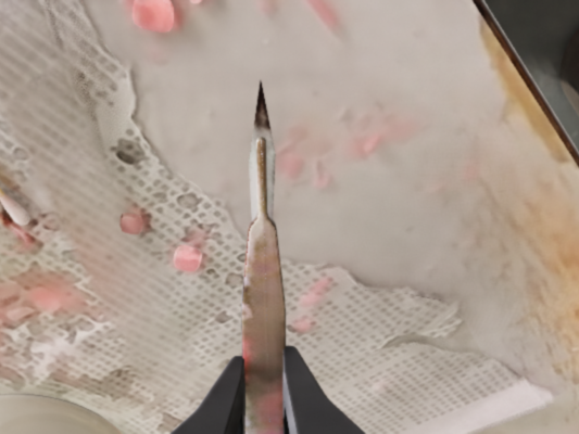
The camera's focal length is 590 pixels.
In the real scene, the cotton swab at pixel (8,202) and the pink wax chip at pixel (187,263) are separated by 6 centimeters, point to point.
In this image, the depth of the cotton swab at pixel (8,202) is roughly 18 centimeters.
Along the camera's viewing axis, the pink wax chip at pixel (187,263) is 20 centimeters out.
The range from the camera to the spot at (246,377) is 15 centimeters.
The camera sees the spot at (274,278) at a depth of 14 centimeters.
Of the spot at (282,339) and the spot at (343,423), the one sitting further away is the spot at (282,339).
